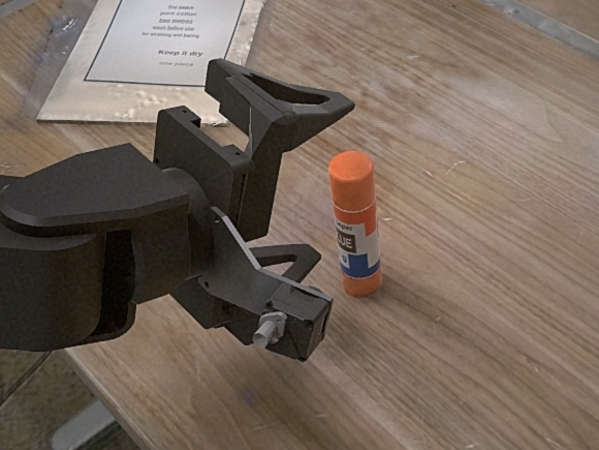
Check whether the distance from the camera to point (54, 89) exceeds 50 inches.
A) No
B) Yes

A) No

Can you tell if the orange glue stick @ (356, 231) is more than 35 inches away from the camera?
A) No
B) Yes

A) No

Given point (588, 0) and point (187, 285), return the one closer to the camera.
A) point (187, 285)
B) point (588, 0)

A) point (187, 285)

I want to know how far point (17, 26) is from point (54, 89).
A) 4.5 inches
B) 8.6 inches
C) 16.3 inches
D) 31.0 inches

A) 4.5 inches

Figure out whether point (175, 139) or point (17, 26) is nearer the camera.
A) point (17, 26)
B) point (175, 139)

B) point (175, 139)

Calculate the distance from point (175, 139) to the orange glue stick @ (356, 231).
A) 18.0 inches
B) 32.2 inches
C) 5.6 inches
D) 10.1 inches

C) 5.6 inches

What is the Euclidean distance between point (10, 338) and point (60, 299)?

1.2 inches

